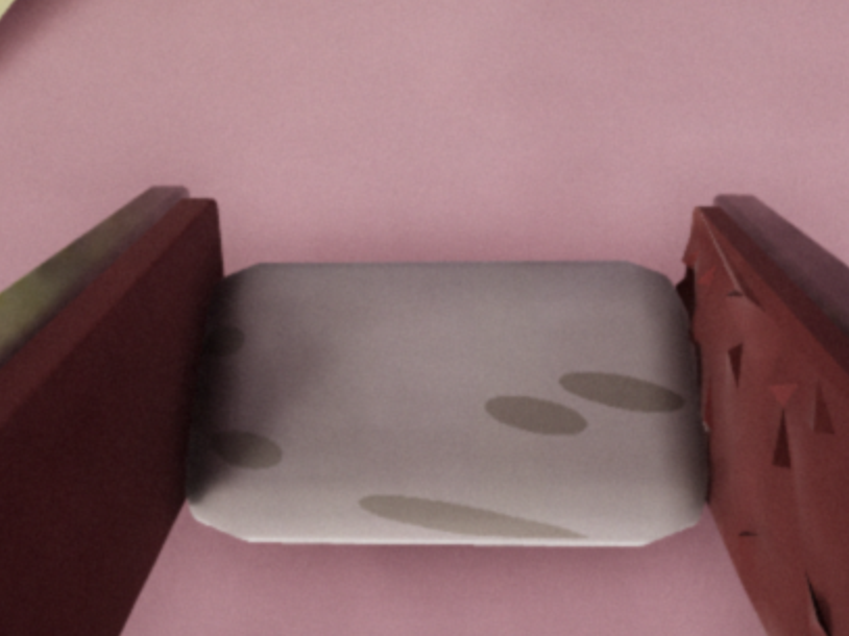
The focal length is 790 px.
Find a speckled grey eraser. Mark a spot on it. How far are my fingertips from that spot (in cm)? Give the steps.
Where the fingertips would meet: pixel (444, 307), depth ≈ 7.5 cm
Speckled grey eraser: pixel (426, 357), depth ≈ 6.5 cm
Forward = object depth - fingertip depth = 6.5 - 7.5 = -1.0 cm
Right of the fingertips ≈ -0.2 cm
Down from the fingertips ≈ 0.3 cm
Distance = sqrt(forward^2 + right^2 + down^2) = sqrt((-1.0)^2 + (-0.2)^2 + 0.3^2) = 1.1 cm
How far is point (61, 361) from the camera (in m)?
0.044
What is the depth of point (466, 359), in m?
0.065
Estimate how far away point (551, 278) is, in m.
0.068
